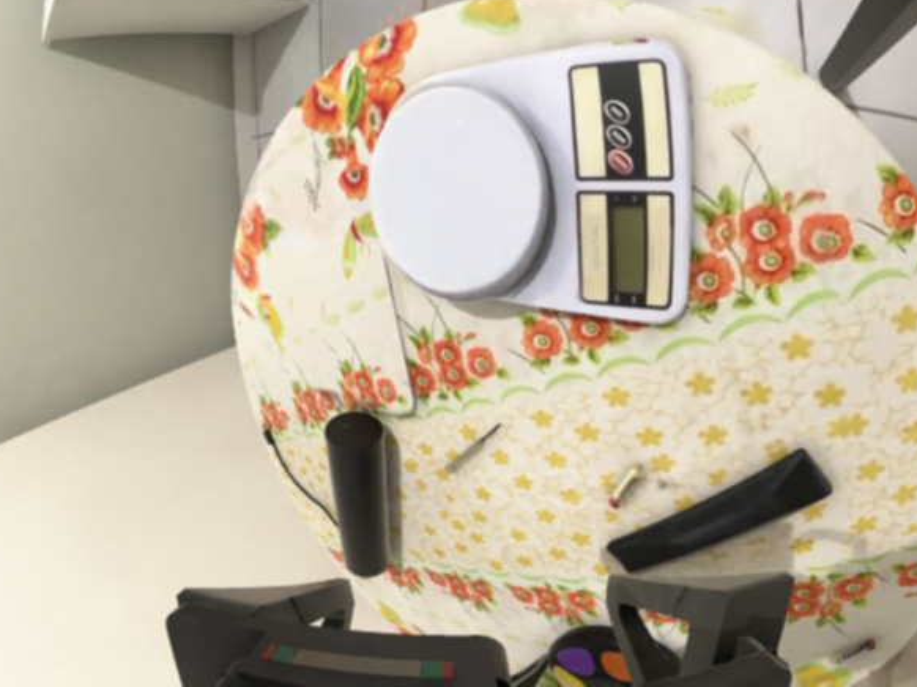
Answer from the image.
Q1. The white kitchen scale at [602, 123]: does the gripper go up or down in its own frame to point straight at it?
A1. up

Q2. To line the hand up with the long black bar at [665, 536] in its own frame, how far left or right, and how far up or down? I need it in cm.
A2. right by 13.9 centimeters, down by 4.1 centimeters

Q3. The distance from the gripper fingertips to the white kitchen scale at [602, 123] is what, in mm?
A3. 233 millimeters

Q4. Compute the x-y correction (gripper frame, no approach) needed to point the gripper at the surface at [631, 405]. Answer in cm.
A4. right by 10.6 centimeters, up by 5.6 centimeters

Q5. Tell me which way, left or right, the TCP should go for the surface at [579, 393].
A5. right

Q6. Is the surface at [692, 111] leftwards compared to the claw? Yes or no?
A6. no

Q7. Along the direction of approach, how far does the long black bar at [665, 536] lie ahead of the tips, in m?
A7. 0.139 meters

